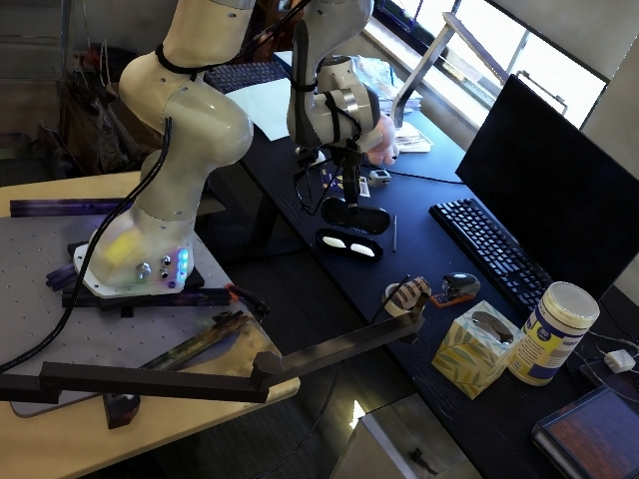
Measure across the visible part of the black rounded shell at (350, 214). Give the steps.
Actual size ≈ 17.0 cm
Edge pixels: (321, 207), (389, 225)
Size in pixels = sqrt((389 - 321)^2 + (225 - 207)^2) = 70 px
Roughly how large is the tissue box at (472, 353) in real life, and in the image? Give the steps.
Actual size ≈ 16.8 cm
Edge pixels: (450, 380), (503, 316)
Size in pixels = sqrt((503 - 450)^2 + (380 - 316)^2) = 83 px
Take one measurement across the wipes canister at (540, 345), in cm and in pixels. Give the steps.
Actual size ≈ 22.9 cm
Edge pixels: (517, 377), (582, 289)
Size in pixels = sqrt((582 - 517)^2 + (377 - 289)^2) = 109 px
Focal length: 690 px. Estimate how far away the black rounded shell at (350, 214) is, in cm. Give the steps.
Depth = focal length * actual size / size in pixels = 690 * 17.0 / 70 = 167.6 cm
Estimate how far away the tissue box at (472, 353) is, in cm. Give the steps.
Depth = focal length * actual size / size in pixels = 690 * 16.8 / 83 = 139.7 cm
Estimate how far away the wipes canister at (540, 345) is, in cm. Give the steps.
Depth = focal length * actual size / size in pixels = 690 * 22.9 / 109 = 145.0 cm
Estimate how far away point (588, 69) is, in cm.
203.6
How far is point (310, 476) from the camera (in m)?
1.986
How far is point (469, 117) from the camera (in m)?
2.335
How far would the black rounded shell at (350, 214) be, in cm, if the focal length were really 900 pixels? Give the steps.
Depth = focal length * actual size / size in pixels = 900 * 17.0 / 70 = 218.6 cm
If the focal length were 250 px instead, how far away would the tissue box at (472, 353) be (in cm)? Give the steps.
Depth = focal length * actual size / size in pixels = 250 * 16.8 / 83 = 50.6 cm
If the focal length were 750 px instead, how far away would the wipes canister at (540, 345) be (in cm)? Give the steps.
Depth = focal length * actual size / size in pixels = 750 * 22.9 / 109 = 157.6 cm
